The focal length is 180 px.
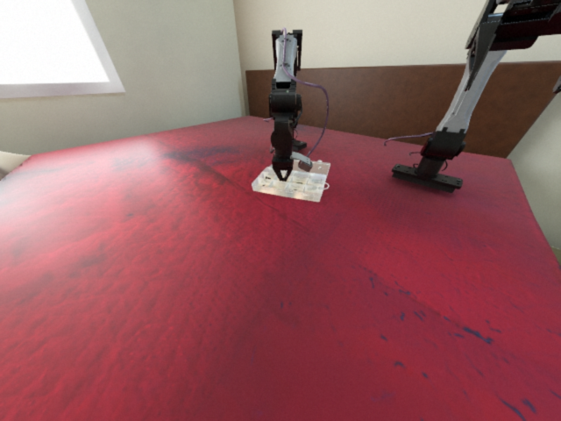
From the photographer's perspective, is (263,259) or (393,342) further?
(263,259)

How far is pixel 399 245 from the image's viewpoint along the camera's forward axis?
16.40 inches

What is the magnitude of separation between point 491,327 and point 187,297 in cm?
49.7

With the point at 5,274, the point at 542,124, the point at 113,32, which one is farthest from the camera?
the point at 113,32

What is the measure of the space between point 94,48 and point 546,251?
2.023 metres

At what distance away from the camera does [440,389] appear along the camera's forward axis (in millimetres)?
217

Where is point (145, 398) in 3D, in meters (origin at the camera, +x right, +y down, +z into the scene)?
(-0.169, 0.236, 0.222)

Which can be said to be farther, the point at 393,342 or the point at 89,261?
the point at 89,261

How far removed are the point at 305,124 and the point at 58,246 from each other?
147.9 centimetres

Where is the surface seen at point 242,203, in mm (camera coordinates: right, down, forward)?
(-120, -21, 557)

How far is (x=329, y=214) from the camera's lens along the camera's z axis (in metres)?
0.513

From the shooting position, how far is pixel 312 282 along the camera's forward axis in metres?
0.344

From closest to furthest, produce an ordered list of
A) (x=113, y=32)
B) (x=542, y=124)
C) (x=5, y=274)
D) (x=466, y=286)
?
(x=466, y=286) < (x=5, y=274) < (x=542, y=124) < (x=113, y=32)

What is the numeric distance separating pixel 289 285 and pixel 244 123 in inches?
59.03

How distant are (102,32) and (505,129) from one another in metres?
2.159

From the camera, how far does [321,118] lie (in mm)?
1331

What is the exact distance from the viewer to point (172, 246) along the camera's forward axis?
418 mm

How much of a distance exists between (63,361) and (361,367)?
41.8 cm

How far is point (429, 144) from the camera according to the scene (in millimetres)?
540

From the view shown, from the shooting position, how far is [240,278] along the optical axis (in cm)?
35.2

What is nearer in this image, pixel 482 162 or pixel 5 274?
pixel 5 274

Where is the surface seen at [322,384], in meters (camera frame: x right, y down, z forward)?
(0.054, 0.226, 0.230)

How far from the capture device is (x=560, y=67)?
0.652 m
